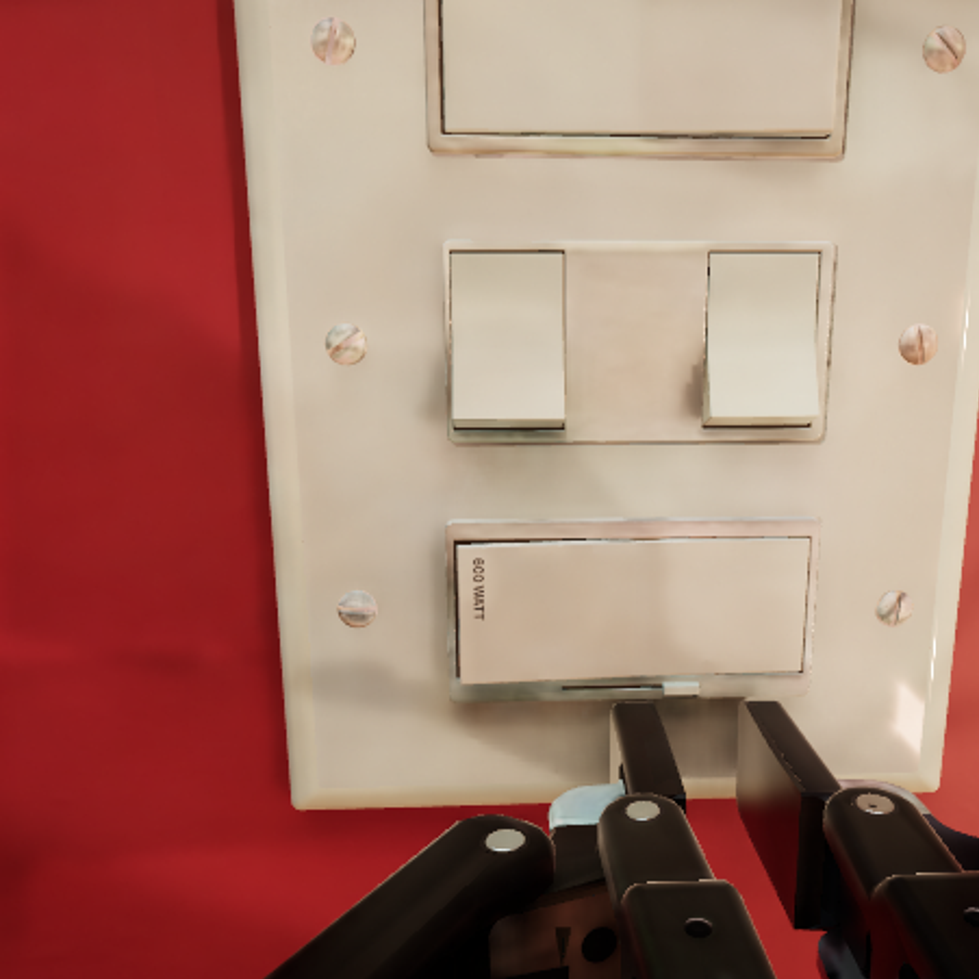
In the camera picture, the vertical way to aim at pixel 100,213 is up.
The distance between the lens and pixel 100,213 is 153 mm.
Relative to my fingers, pixel 100,213 is on my left.
